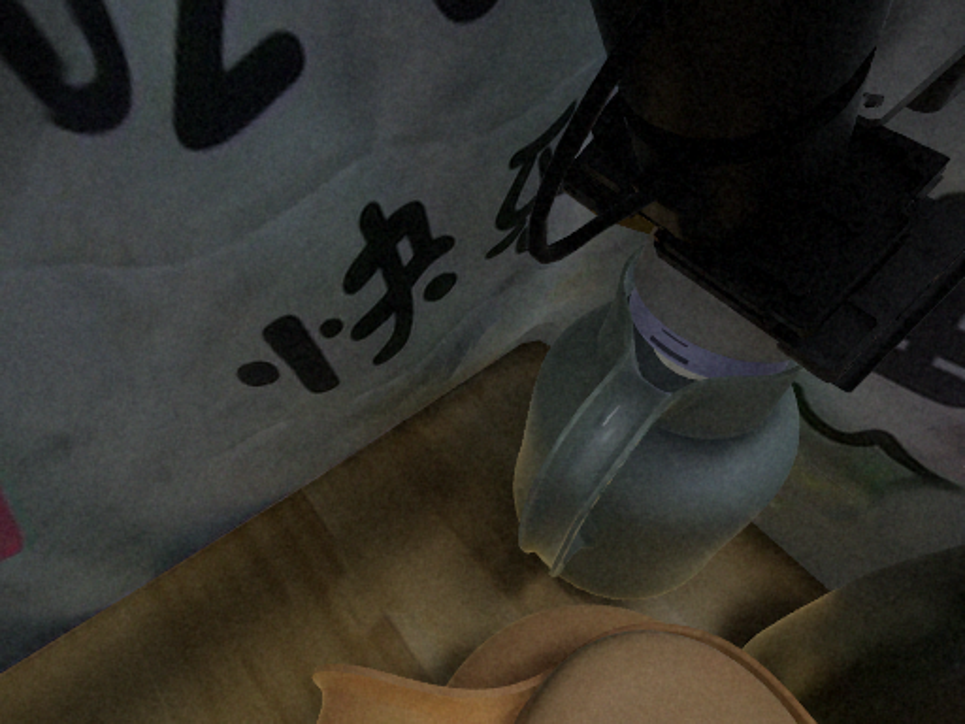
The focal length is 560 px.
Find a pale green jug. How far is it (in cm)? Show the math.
Location: (604, 502)
Opposite edges: (540, 367), (748, 525)
Size in pixels = √((748 - 540)² + (525 - 367)²) = 261 px
Physical size ≈ 13.8 cm
Depth = focal length · physical size / size in pixels = 560 · 13.8 / 261 = 29.6 cm
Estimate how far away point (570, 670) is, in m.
0.16
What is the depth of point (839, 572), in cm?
41.5
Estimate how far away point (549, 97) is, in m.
0.28
